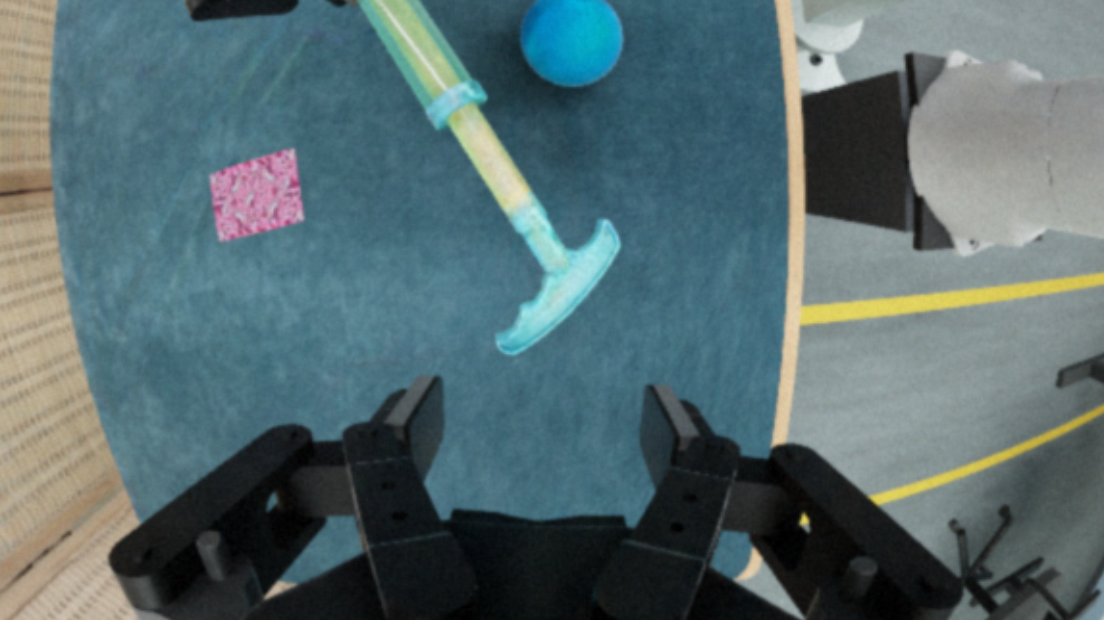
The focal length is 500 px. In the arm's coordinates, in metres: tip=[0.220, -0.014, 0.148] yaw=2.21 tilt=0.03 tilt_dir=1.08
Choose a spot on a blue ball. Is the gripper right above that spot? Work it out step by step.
Blue ball: pixel (552, 43)
Going straight down, the gripper lands at: (543, 313)
Offset right in the picture: about 0.000 m
Offset up in the picture: about 0.151 m
Picture right, in the arm's axes = (cos(yaw), sin(yaw)) = (cos(2.21), sin(2.21)) = (-0.597, 0.803)
Picture up, in the arm's axes = (-sin(yaw), cos(yaw)) = (-0.803, -0.597)
Move = offset right * picture right + offset up * picture up = 0.000 * (-0.597, 0.803) + 0.151 * (-0.803, -0.597) = (-0.121, -0.090) m
Target = tip + move = (0.220, -0.014) + (-0.121, -0.090) = (0.099, -0.104) m
Distance to move = sqrt((-0.121)^2 + (-0.090)^2) = 0.151 m
Lined up (within 0.02 m)? 0.151 >= 0.02, so no
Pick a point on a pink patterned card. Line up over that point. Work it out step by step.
Pink patterned card: pixel (274, 193)
Going straight down, the gripper lands at: (543, 313)
Offset right in the picture: about -0.210 m
Offset up in the picture: about 0.059 m
Picture right, in the arm's axes = (cos(yaw), sin(yaw)) = (cos(2.21), sin(2.21)) = (-0.597, 0.803)
Picture up, in the arm's axes = (-sin(yaw), cos(yaw)) = (-0.803, -0.597)
Move = offset right * picture right + offset up * picture up = -0.210 * (-0.597, 0.803) + 0.059 * (-0.803, -0.597) = (0.078, -0.204) m
Target = tip + move = (0.220, -0.014) + (0.078, -0.204) = (0.298, -0.218) m
Distance to move = sqrt(0.078^2 + (-0.204)^2) = 0.218 m
Lined up before moving (within 0.02 m)? 0.218 >= 0.02, so no
